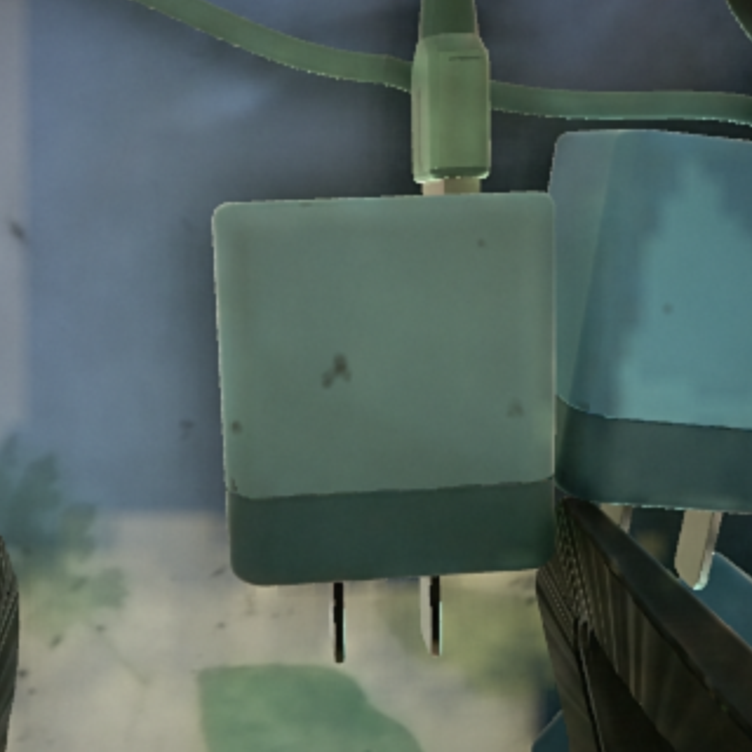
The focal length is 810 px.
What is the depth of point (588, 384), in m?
0.096
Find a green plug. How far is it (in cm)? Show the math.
Location: (393, 417)
Edge pixels: (213, 267), (554, 250)
Apparent span = √((554 - 213)² + (267 - 250)²) = 341 px
Physical span ≈ 3.8 cm
Depth = focal length × physical span / apparent span = 810 × 3.8 / 341 = 9.0 cm
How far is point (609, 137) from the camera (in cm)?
9.5
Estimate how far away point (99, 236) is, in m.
0.113
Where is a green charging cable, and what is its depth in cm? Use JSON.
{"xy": [320, 57], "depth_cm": 10.6}
